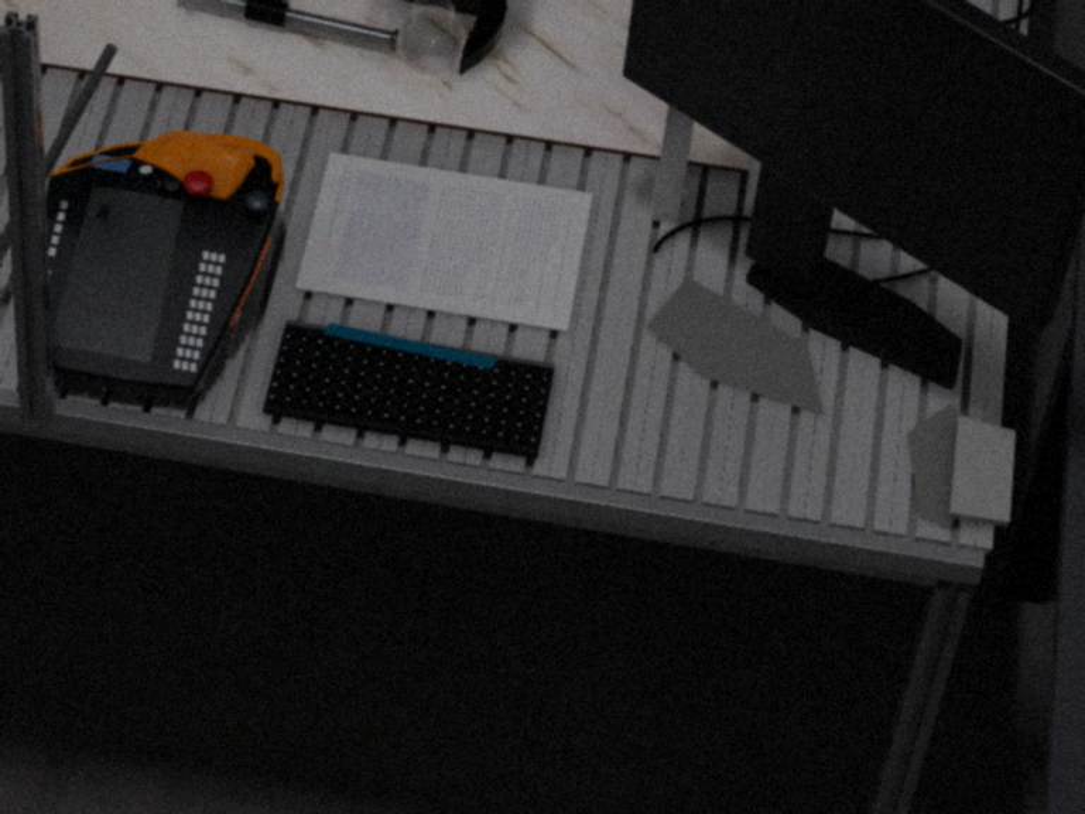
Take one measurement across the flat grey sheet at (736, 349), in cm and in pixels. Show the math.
True span ≈ 20.1 cm
Edges: (661, 308), (819, 396)
Span in pixels = √((819 − 661)² + (396 − 308)²) = 181 px
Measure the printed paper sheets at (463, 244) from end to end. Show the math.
True span ≈ 29.7 cm
Edges: (312, 220), (580, 263)
Span in pixels = √((580 − 312)² + (263 − 220)²) = 271 px
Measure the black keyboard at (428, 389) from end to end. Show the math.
True span ≈ 28.9 cm
Edges: (274, 364), (546, 409)
Span in pixels = √((546 − 274)² + (409 − 364)²) = 276 px
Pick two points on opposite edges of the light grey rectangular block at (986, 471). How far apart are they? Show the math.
True span ≈ 6.5 cm
Edges: (952, 468), (1012, 474)
Span in pixels = √((1012 − 952)² + (474 − 468)²) = 60 px
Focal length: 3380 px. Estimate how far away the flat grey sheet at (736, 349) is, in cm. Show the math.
Depth = focal length × true span / span in pixels = 3380 × 20.1 / 181 = 375.3 cm
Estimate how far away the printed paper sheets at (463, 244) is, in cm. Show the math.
Depth = focal length × true span / span in pixels = 3380 × 29.7 / 271 = 370.4 cm
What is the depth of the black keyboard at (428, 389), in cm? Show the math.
Depth = focal length × true span / span in pixels = 3380 × 28.9 / 276 = 353.9 cm
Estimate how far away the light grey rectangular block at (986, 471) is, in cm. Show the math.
Depth = focal length × true span / span in pixels = 3380 × 6.5 / 60 = 366.2 cm
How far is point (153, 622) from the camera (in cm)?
424.8
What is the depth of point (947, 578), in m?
3.487
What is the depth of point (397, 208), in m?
3.725
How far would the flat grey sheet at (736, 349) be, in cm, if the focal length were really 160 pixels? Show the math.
Depth = focal length × true span / span in pixels = 160 × 20.1 / 181 = 17.8 cm
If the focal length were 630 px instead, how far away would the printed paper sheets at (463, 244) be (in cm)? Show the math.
Depth = focal length × true span / span in pixels = 630 × 29.7 / 271 = 69.0 cm
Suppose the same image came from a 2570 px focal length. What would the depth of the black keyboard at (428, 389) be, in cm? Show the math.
Depth = focal length × true span / span in pixels = 2570 × 28.9 / 276 = 269.1 cm
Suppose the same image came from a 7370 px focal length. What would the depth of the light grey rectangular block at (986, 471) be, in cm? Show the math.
Depth = focal length × true span / span in pixels = 7370 × 6.5 / 60 = 798.4 cm
